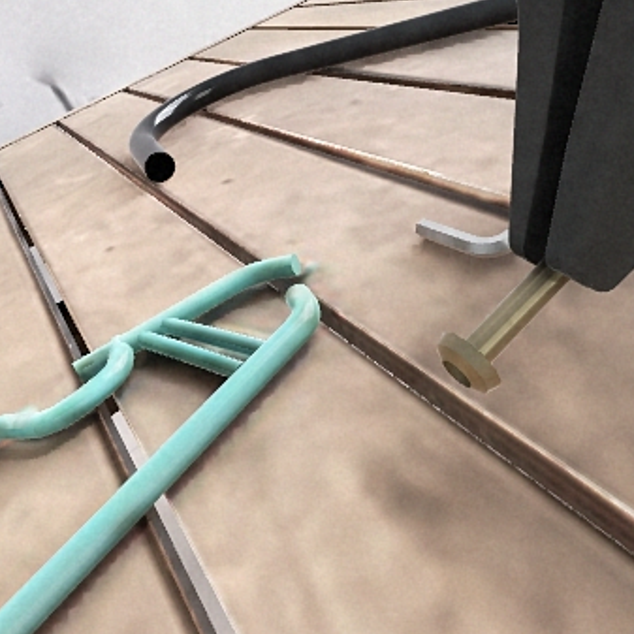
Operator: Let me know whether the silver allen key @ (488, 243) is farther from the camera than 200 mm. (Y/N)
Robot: N.
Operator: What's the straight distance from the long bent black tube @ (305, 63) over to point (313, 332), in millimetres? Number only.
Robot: 203
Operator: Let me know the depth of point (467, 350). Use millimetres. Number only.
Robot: 89
